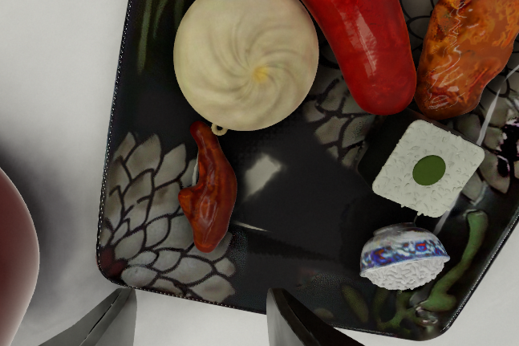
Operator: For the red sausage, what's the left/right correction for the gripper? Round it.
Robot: Around 6cm to the right.
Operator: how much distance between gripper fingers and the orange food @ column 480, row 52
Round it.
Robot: Estimated at 15cm.
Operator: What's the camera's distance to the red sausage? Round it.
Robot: 17cm, roughly.
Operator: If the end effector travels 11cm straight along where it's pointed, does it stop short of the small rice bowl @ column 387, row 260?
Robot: No.
